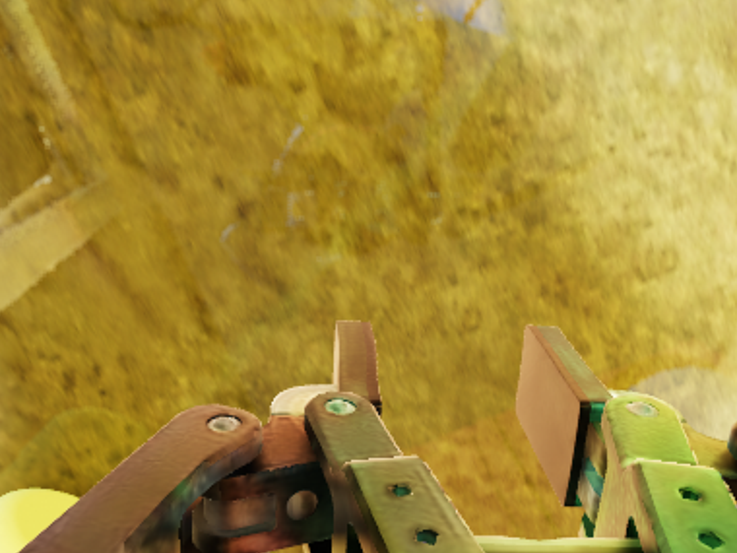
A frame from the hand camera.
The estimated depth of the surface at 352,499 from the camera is 3.8 inches.
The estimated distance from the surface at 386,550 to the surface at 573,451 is 2.5 inches.
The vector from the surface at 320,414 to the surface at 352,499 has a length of 1.0 inches.
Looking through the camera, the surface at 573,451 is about 5.5 inches away.
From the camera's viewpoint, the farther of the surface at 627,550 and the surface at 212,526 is the surface at 212,526.
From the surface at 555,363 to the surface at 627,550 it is 2.2 inches.
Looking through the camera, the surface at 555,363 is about 5.9 inches away.
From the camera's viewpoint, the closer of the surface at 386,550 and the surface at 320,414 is the surface at 386,550.
